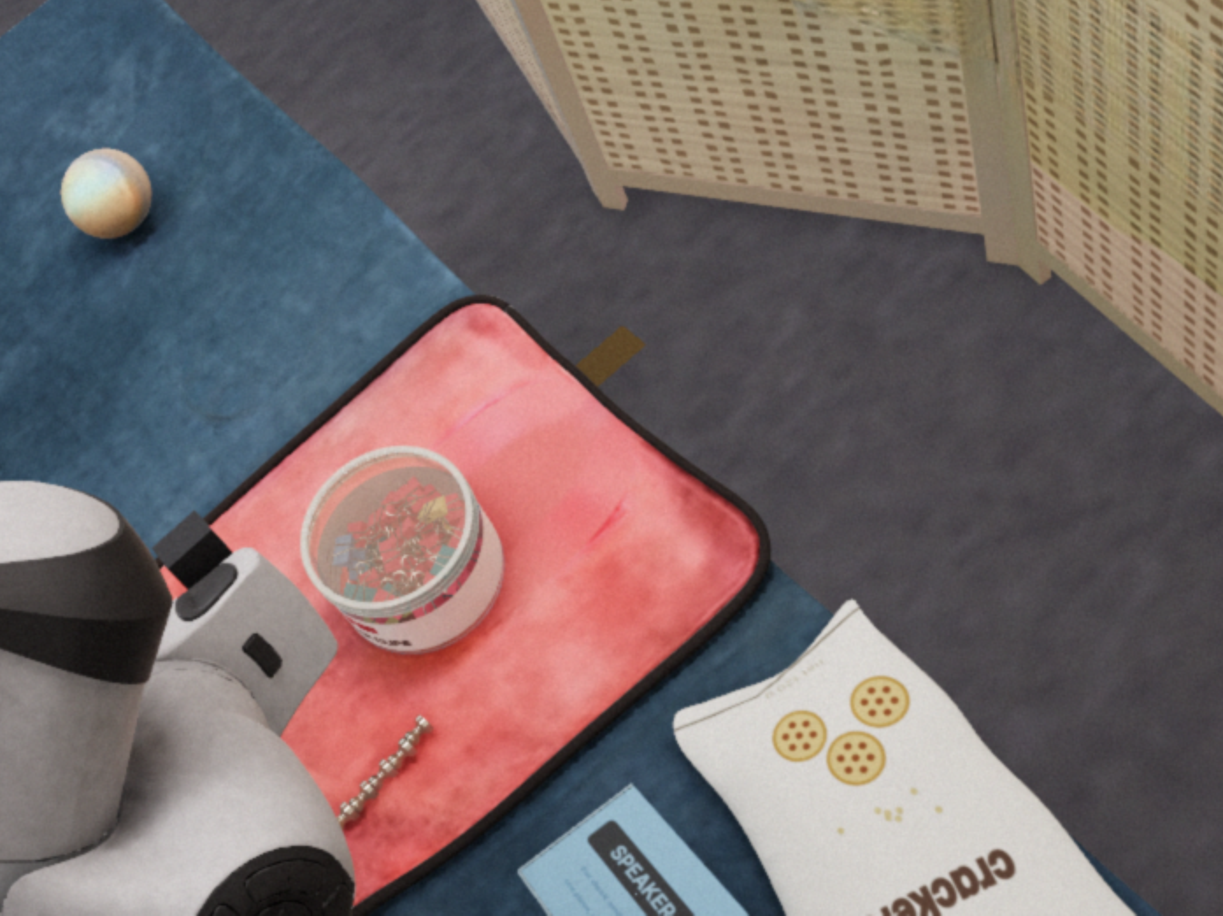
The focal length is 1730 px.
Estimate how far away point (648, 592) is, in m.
0.992
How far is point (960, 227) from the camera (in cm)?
188.7
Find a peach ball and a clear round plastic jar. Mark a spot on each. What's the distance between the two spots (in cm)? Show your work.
Peach ball: at (106, 206), depth ≈ 124.6 cm
Clear round plastic jar: at (446, 616), depth ≈ 99.0 cm
Offset in the image plane ≈ 36.1 cm
Depth offset = 124.6 − 99.0 = 25.6 cm
Straight-line distance = √(offset in the image plane² + depth offset²) = √(36.1² + 25.6²) = 44.3 cm
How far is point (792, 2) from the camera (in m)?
1.693
